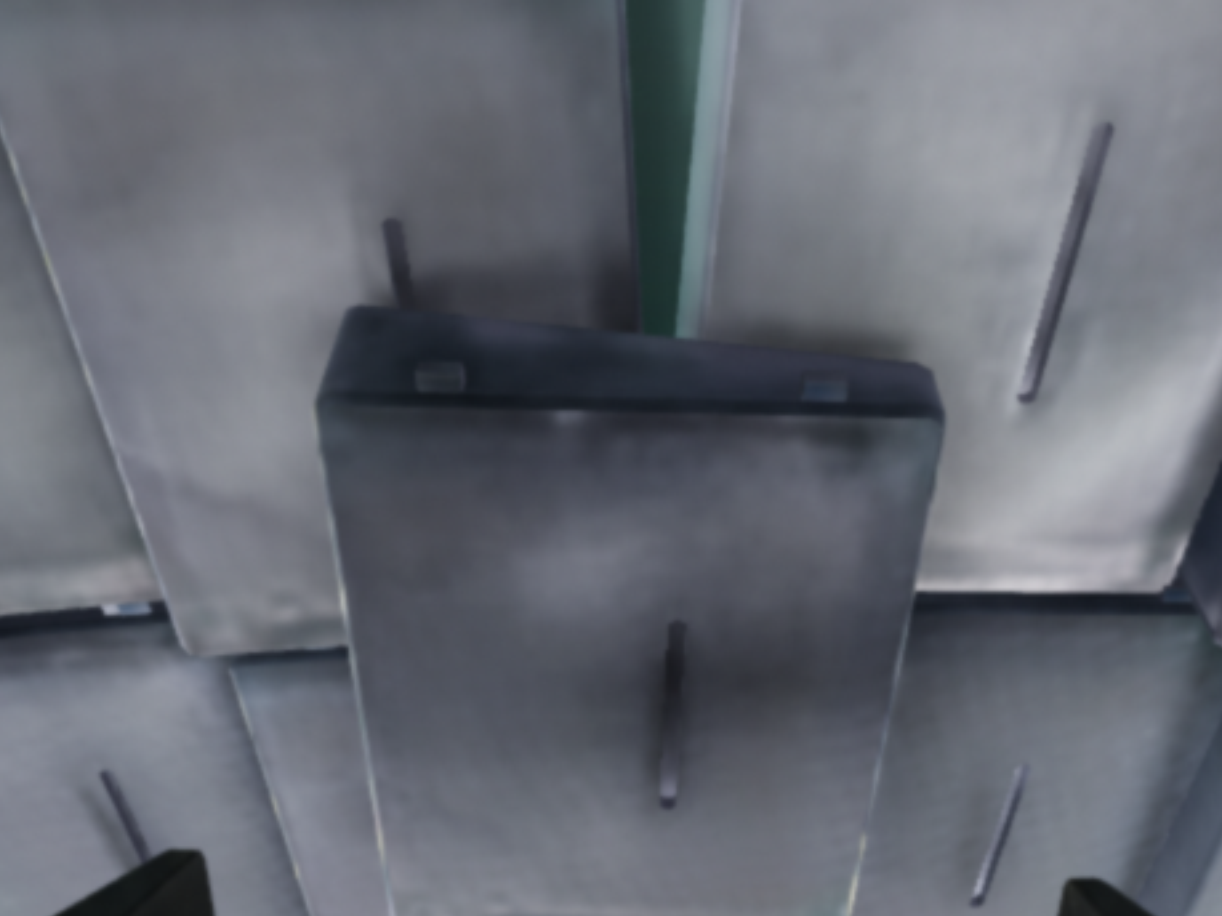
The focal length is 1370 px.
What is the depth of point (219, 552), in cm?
15.0
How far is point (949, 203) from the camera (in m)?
0.119
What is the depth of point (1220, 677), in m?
0.158
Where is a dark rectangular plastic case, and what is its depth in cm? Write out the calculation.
Location: (549, 680)
Opposite edges: (343, 615), (899, 673)
Apparent span = sqrt((899 - 343)^2 + (673 - 615)^2) = 559 px
True span ≈ 5.6 cm
Distance = focal length * true span / apparent span = 1370 * 5.6 / 559 = 13.7 cm
